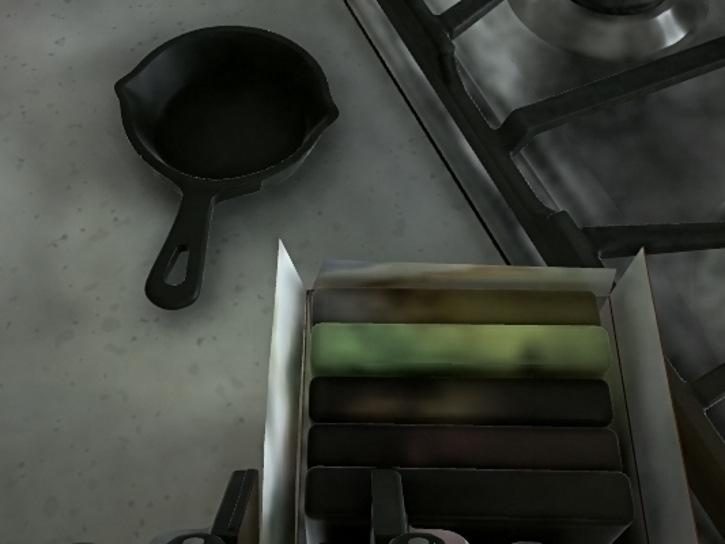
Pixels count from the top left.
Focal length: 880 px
Operator: how far away is the green packet at (327, 348) from the camera in this shot
Give it in metres. No need to be exact. Number only.
Robot: 0.23
Operator: Which is the far one, the point at (531, 2) or the small black pan at (196, 127)?
Robot: point at (531, 2)
Operator: Depth of the point at (533, 527) from the viewer, in metres? No need to be exact. Number only.
Robot: 0.21
Operator: Judge whether the point at (212, 271) lies more than 0.2 metres away from the camera. True or false?
Robot: True.
